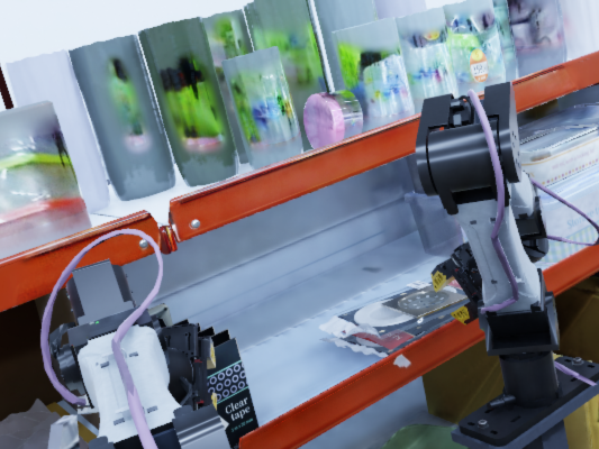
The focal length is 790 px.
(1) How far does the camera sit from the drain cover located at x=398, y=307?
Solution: 1219 mm.
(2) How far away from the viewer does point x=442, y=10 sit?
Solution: 1195 mm.
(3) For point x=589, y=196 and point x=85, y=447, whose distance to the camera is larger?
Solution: Point x=589, y=196.
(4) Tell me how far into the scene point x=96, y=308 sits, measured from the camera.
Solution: 716 mm.
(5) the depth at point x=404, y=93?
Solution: 1148 mm.
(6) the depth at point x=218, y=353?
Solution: 993 mm.
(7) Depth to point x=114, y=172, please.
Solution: 1162 mm.
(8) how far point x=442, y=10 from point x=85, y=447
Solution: 827 mm.
